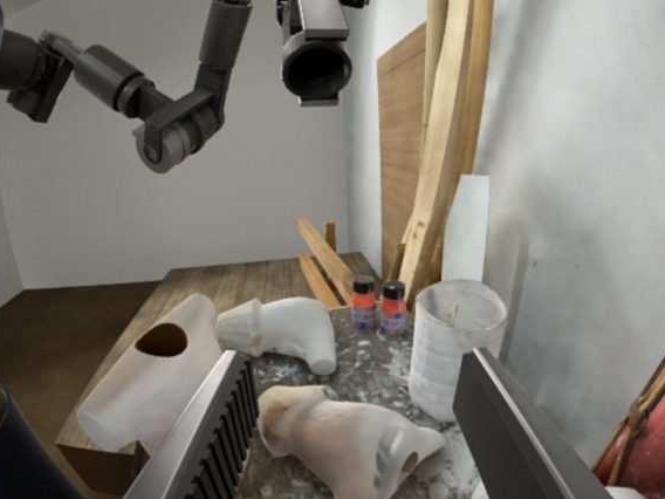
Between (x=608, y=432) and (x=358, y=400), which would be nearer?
(x=358, y=400)

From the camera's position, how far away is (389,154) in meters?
1.438

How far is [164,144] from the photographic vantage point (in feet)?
1.331

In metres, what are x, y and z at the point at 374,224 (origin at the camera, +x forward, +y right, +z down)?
(1.908, 0.239, -0.144)

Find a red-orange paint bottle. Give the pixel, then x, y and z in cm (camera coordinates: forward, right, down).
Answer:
[397, 320], at (50.2, 10.0, 10.9)

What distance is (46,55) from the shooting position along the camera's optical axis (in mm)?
378

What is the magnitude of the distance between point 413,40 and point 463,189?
2.337ft

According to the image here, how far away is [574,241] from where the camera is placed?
505mm

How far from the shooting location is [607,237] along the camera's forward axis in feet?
1.436

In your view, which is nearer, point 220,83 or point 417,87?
point 220,83

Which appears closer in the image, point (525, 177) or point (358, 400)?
point (358, 400)

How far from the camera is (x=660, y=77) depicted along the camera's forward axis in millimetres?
278

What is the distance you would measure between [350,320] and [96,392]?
1.501 ft

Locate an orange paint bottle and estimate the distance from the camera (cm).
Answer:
[365,310], 52.5 cm

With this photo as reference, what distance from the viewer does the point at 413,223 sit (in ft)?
2.411

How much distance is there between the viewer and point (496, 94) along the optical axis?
63.9 centimetres

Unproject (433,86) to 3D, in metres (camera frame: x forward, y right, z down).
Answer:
(0.546, 0.185, -0.300)

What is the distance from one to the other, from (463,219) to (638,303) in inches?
15.09

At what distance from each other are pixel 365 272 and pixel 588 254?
4.966ft
